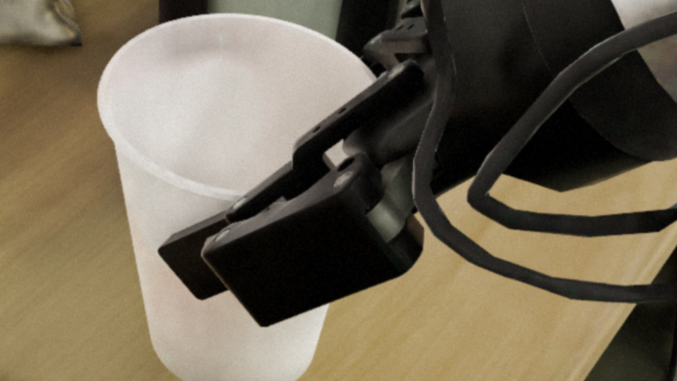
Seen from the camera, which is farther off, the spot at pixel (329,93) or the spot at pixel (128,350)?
The farther one is the spot at pixel (128,350).

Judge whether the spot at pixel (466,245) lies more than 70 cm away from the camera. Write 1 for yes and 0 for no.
0

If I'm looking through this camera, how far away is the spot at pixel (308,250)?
About 35.3 cm from the camera.

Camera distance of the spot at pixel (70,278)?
67.7 cm.

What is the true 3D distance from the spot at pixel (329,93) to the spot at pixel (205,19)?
Close to 4.8 cm.

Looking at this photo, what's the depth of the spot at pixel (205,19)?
Looks like 46.0 cm.

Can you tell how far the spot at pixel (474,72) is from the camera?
Maybe 34.4 cm.

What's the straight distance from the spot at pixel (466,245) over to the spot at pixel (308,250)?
Best guess: 5.2 cm.

